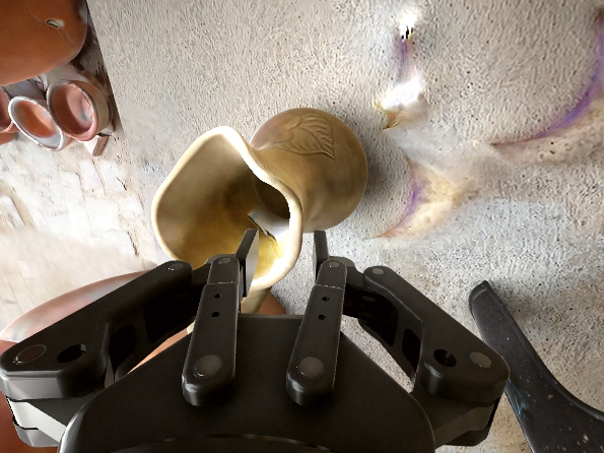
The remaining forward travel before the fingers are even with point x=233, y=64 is 32.2 cm.
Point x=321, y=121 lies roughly 19.5 cm from the fingertips.
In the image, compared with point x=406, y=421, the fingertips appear higher.
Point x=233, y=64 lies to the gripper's left.
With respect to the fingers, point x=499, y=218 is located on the right.
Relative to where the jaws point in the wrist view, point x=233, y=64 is 14.6 cm up.
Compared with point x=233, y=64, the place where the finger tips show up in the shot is lower.
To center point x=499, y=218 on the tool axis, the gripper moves 27.7 cm right and 6.2 cm down.
